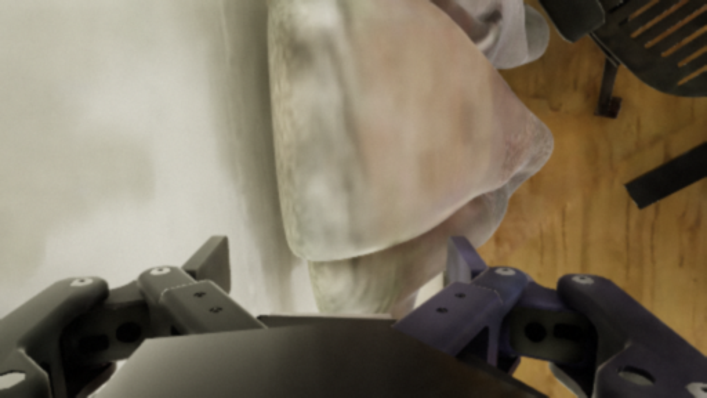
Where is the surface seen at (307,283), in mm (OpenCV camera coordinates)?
(-35, 65, 366)

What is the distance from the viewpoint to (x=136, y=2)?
7.50 inches

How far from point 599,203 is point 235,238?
122.6 centimetres

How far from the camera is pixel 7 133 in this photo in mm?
141

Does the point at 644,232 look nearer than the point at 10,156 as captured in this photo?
No

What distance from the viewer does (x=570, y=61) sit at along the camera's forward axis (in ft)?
3.984

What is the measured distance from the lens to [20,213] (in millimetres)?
145

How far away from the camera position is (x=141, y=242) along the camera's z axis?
0.194 meters

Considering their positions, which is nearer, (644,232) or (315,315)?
(315,315)

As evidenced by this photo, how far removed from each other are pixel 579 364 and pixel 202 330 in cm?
9.4

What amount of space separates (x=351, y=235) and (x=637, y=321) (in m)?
0.122

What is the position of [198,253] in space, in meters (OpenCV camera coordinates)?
(-0.049, 0.017, 0.152)

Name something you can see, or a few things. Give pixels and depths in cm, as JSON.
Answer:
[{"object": "black chair", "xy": [599, 22], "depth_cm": 55.6}]

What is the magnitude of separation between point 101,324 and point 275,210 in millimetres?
192

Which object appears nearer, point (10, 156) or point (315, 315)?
point (315, 315)

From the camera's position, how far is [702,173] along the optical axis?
1.112 metres

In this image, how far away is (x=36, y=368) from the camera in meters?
0.085

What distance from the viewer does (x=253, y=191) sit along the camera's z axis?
0.931 ft
